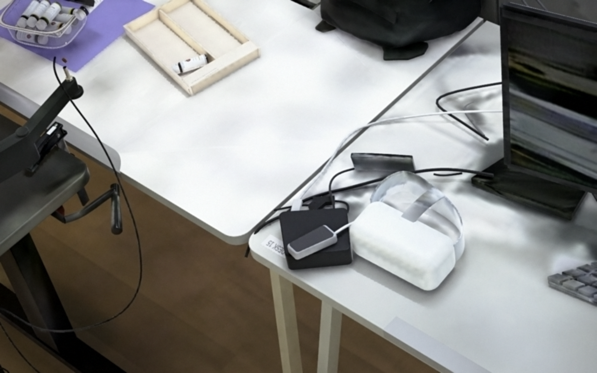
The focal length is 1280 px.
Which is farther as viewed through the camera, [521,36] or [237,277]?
[237,277]

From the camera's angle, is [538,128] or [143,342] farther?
[143,342]

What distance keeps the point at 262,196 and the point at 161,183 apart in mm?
211

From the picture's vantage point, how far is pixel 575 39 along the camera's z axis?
1978mm

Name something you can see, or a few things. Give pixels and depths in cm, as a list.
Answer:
- wooden box [188,37]: 277.7 cm
- small rectangular box [314,238]: 226.0 cm
- headset [381,232]: 222.0 cm

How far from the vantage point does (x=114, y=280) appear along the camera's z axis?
10.888ft

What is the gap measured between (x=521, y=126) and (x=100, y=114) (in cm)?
93.3

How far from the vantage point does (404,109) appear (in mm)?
2545

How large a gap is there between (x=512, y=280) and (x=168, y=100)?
86.0cm

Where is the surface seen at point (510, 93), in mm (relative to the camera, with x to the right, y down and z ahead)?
(355, -154, 2141)

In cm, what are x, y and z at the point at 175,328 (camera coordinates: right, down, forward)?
(-30.6, 35.1, 317.9)

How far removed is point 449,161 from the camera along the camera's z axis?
2426 millimetres

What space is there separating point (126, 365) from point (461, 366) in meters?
1.239

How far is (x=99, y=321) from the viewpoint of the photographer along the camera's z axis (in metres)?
3.230

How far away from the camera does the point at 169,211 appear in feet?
11.359

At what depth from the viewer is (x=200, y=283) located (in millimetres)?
3268

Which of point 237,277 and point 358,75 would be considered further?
point 237,277

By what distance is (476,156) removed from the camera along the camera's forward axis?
2.424 meters
